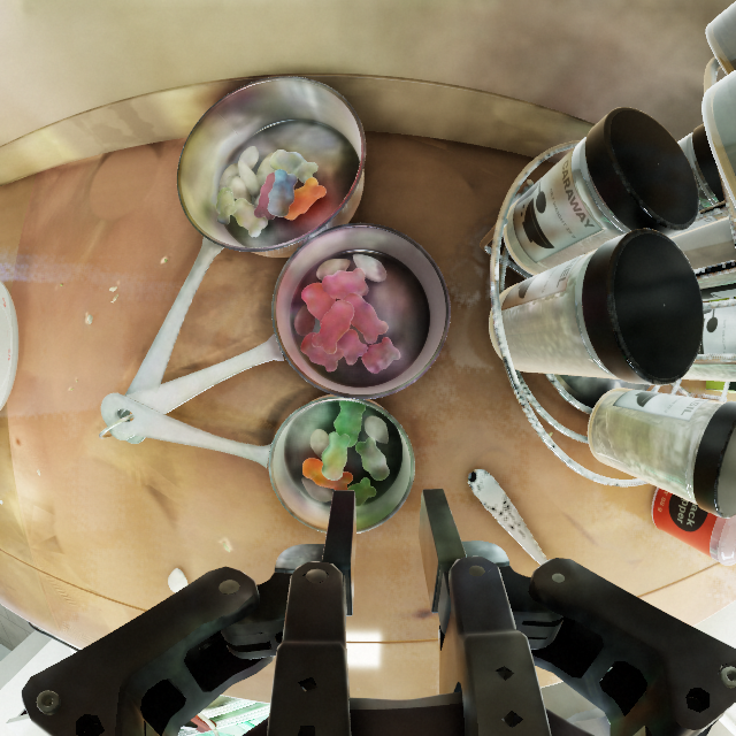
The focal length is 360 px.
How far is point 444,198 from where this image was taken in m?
0.178

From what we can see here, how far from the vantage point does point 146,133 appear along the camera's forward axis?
156 millimetres

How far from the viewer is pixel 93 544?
0.570 ft

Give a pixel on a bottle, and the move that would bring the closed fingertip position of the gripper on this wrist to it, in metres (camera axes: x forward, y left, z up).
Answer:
[626, 424], offset (0.021, -0.113, 0.023)

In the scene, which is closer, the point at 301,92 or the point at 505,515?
the point at 301,92

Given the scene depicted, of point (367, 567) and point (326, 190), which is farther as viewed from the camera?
point (367, 567)

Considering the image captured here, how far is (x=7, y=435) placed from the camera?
169 millimetres

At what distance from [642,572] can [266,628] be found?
11.15 inches

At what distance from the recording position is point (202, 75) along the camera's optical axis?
121 mm

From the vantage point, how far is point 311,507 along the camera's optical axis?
166 millimetres

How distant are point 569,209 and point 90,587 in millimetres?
352

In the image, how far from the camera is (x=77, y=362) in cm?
17.1

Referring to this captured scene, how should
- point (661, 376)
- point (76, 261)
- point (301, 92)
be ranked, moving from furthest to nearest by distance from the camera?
point (76, 261), point (301, 92), point (661, 376)

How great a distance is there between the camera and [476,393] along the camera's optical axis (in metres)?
0.181

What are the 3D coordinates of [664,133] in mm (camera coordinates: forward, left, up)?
(76, -100, 79)

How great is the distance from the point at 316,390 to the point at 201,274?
7.8 cm

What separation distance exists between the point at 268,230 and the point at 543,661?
20.2 cm

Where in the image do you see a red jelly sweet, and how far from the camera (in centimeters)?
[335,288], 16.6 centimeters

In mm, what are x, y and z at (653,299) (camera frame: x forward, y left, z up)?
(76, -78, 19)
